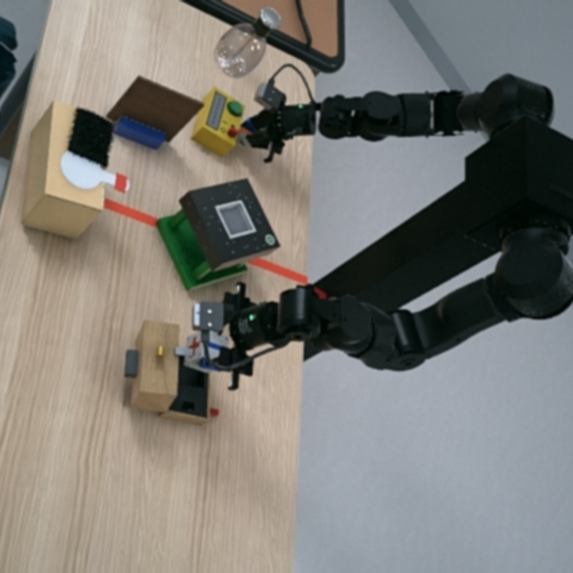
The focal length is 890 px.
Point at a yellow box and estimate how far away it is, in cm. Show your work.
Pixel: (222, 137)
Edges: (209, 150), (227, 94)
Span in the image = sqrt((227 - 209)**2 + (150 - 94)**2) = 59 px
Real span ~ 11.3 cm
Distance from the camera = focal length * real span / span in the image = 890 * 11.3 / 59 = 170.5 cm
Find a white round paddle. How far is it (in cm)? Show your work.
Pixel: (85, 171)
Edges: (61, 164), (125, 190)
Span in the image = sqrt((125 - 61)**2 + (190 - 164)**2) = 69 px
Real span ~ 10.6 cm
Distance from the camera = focal length * real span / span in the image = 890 * 10.6 / 69 = 136.7 cm
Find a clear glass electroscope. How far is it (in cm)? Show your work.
Pixel: (242, 56)
Edges: (220, 70), (256, 34)
Span in the image = sqrt((256 - 220)**2 + (70 - 34)**2) = 51 px
Real span ~ 10.1 cm
Distance from the camera = focal length * real span / span in the image = 890 * 10.1 / 51 = 176.3 cm
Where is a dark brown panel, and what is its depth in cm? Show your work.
Pixel: (165, 118)
Edges: (122, 96), (187, 124)
Span in the image = sqrt((187 - 122)**2 + (124 - 96)**2) = 71 px
Real span ~ 12.5 cm
Distance from the camera = focal length * real span / span in the image = 890 * 12.5 / 71 = 156.7 cm
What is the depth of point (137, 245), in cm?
146.8
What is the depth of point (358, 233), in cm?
296.0
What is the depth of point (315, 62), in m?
1.921
